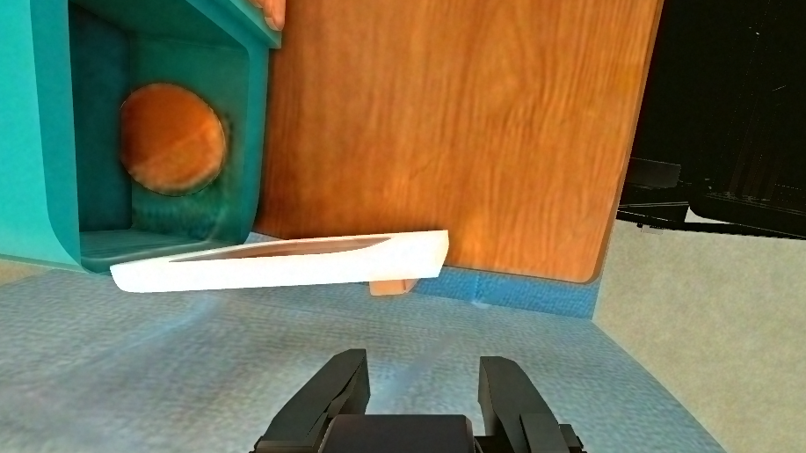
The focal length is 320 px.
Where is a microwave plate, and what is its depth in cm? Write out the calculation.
Pixel: (182, 140)
Opposite edges: (171, 196), (173, 84)
Size in the image = sqrt((173 - 171)^2 + (196 - 84)^2) = 112 px
Physical size ≈ 8.2 cm
Distance = focal length * physical size / size in the image = 320 * 8.2 / 112 = 23.4 cm
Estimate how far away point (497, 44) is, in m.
0.256
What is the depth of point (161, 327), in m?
0.294
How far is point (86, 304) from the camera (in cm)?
31.1
